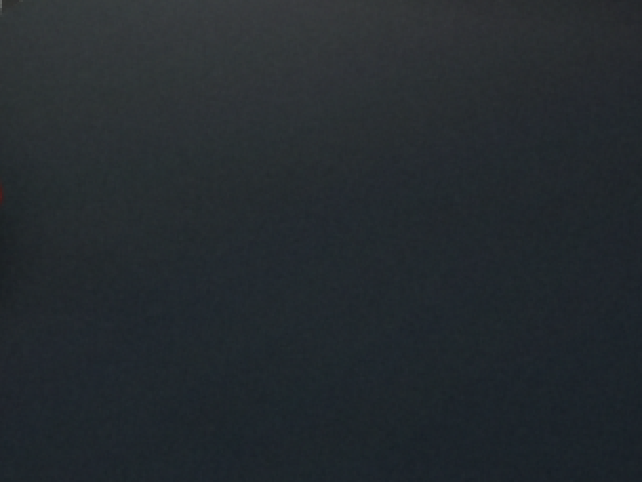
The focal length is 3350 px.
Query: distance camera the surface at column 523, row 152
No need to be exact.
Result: Roughly 0.48 meters.
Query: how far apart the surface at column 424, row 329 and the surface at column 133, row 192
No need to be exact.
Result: Somewhere around 0.05 meters.
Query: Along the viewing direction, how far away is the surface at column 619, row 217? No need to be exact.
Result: Around 0.47 meters.
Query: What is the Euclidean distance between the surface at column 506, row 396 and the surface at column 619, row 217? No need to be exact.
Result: It comes to 0.05 meters.
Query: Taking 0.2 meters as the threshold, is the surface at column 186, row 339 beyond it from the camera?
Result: Yes.
